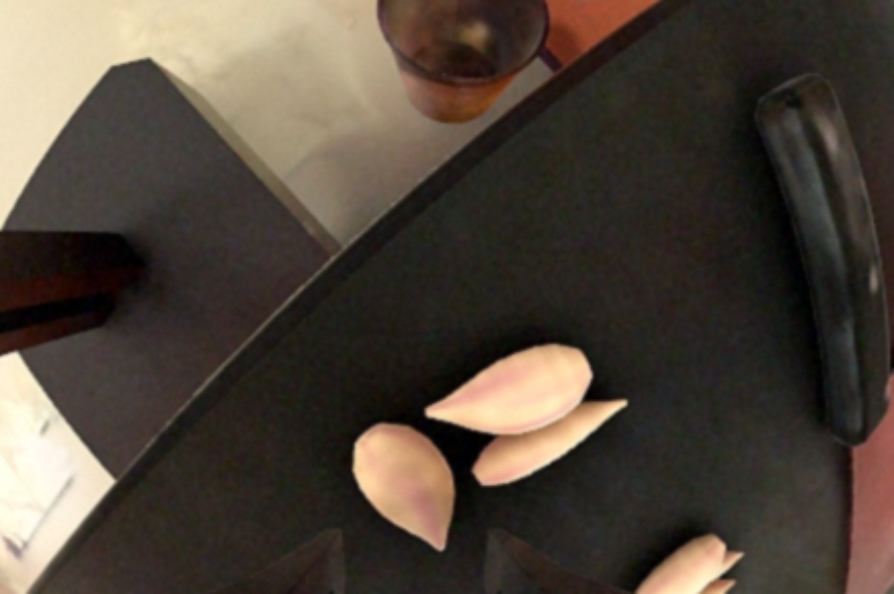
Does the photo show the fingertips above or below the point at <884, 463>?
below

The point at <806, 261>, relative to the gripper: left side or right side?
right

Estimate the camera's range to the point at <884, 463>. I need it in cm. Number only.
9.7

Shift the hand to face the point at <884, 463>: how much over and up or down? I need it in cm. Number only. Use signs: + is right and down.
18.9, 0.7

